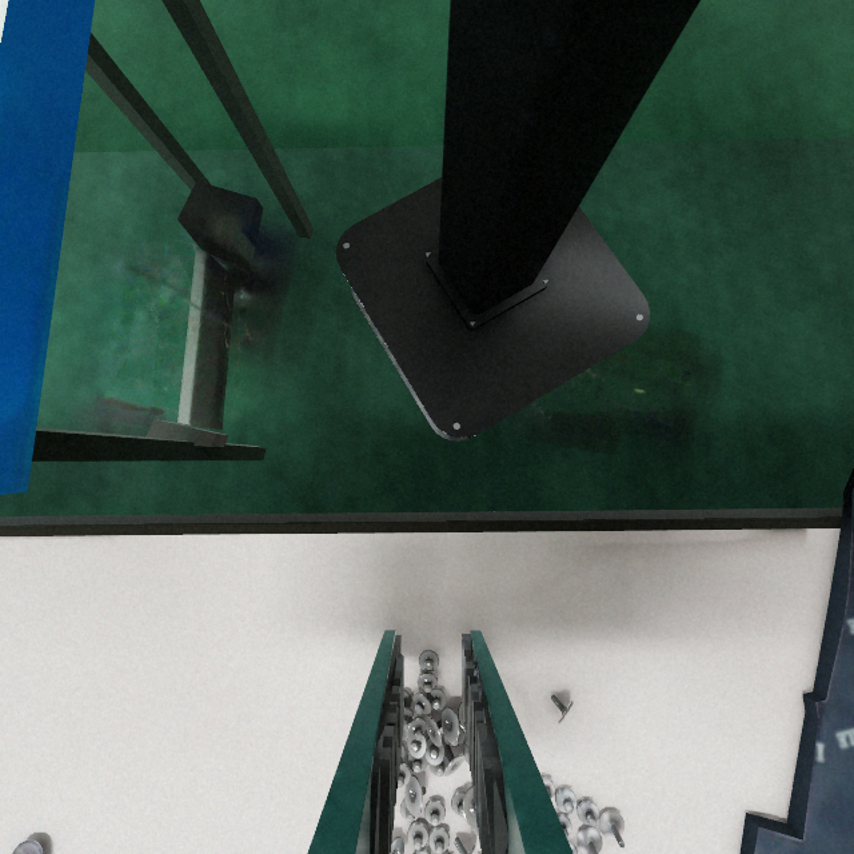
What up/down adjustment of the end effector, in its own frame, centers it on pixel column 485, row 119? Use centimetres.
up 38.4
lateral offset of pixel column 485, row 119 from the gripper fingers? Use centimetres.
right 5.1
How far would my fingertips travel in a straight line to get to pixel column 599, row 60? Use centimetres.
38.0
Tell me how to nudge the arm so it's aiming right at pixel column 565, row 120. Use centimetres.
right 11.1 and up 34.8
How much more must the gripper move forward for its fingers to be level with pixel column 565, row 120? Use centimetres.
9.6
